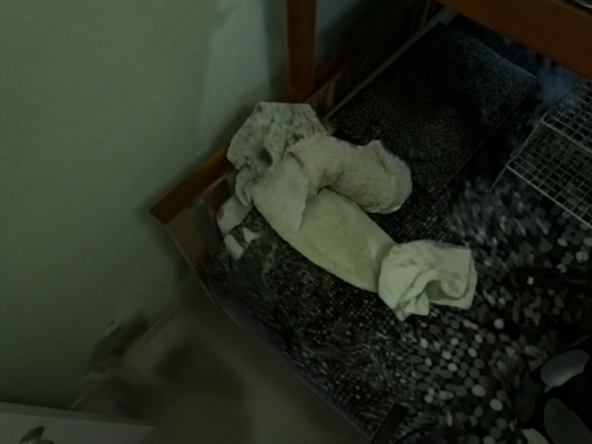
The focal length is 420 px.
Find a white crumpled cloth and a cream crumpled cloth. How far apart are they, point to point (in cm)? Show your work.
White crumpled cloth: at (423, 269), depth ≈ 114.4 cm
Cream crumpled cloth: at (329, 187), depth ≈ 129.0 cm
Offset in the image plane ≈ 34.7 cm
Depth offset = 129.0 - 114.4 = 14.6 cm
Total distance = √(offset in the image plane² + depth offset²) = √(34.7² + 14.6²) = 37.6 cm
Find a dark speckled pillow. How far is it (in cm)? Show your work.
Pixel: (434, 80)
Opposite edges: (392, 61), (483, 143)
Size in the image = √((483 - 392)² + (143 - 61)²) = 122 px
Real size ≈ 45.2 cm
Distance from the camera = focal length × real size / size in the image = 420 × 45.2 / 122 = 155.6 cm
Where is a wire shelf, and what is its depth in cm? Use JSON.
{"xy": [568, 92], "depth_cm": 109.9}
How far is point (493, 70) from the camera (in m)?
1.510
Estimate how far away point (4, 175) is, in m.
0.879
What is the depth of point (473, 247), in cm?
128.2
